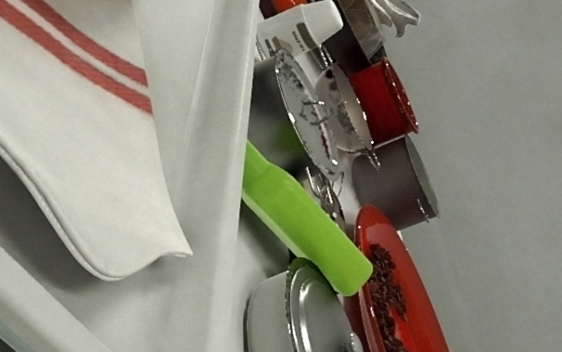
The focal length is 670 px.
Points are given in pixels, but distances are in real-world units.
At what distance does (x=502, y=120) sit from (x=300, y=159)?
63.5 cm

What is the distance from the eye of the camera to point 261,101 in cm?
43.9

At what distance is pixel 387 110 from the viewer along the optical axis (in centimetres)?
67.7

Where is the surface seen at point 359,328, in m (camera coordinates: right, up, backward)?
(0.061, -0.117, -0.527)

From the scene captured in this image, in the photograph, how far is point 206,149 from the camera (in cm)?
35.0

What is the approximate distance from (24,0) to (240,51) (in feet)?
0.632

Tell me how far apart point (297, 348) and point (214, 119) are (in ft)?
0.424

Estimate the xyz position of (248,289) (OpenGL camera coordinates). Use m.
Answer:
(-0.017, -0.059, -0.367)

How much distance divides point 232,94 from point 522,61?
76.2cm

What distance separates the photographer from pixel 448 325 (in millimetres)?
889

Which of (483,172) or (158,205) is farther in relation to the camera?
(483,172)

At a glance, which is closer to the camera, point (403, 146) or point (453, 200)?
point (403, 146)

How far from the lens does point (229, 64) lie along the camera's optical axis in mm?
418

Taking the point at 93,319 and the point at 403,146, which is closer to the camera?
the point at 93,319

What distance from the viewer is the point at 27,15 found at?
24.7 centimetres

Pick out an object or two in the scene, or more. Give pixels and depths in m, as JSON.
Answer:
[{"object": "small perforated bowl", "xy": [341, 110], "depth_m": 0.592}]

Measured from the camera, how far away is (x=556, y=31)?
1.015m

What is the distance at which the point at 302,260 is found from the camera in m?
0.376
